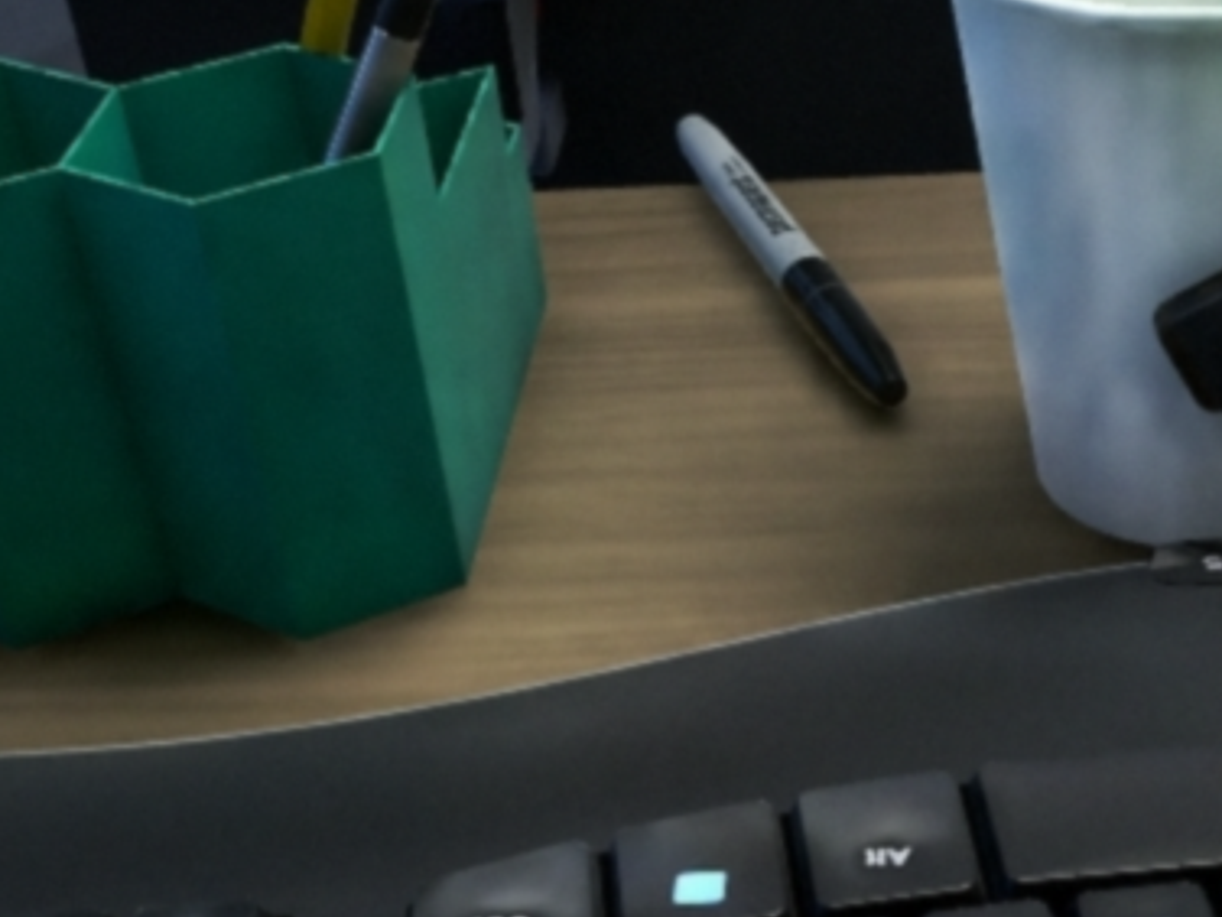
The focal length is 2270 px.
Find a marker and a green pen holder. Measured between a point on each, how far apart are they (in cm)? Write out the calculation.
Marker: pixel (755, 209), depth ≈ 50.2 cm
Green pen holder: pixel (329, 456), depth ≈ 38.4 cm
Gap in the image plane ≈ 8.4 cm
Depth gap = 50.2 - 38.4 = 11.8 cm
Total distance = √(gap in the image plane² + depth gap²) = √(8.4² + 11.8²) = 14.5 cm
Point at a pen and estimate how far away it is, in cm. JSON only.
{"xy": [401, 30], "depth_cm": 37.7}
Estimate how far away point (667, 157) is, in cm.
74.4
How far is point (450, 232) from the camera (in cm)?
40.7
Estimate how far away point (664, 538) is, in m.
0.421
